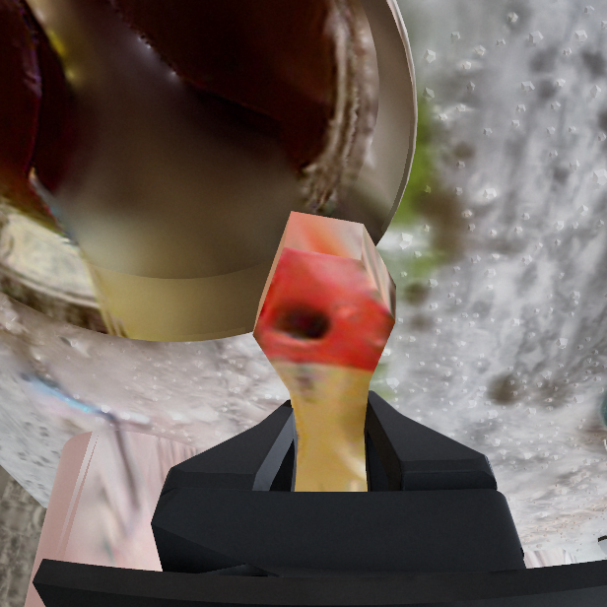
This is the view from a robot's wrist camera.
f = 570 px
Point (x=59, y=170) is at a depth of 21.1 cm.
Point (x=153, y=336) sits 24.2 cm from the camera.
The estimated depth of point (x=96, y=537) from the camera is 32.0 cm.
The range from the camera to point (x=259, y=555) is 9.6 cm.
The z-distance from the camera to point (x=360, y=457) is 19.2 cm.
